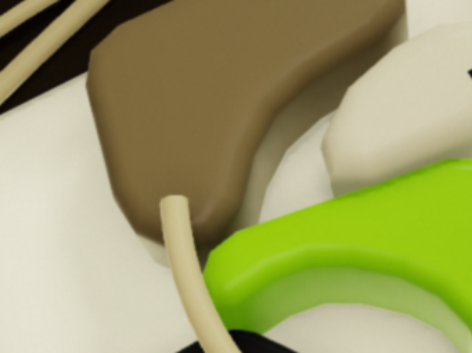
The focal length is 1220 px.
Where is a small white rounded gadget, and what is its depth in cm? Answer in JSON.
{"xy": [431, 103], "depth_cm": 16.9}
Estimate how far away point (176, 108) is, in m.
0.185
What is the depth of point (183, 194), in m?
0.179
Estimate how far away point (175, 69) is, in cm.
18.8
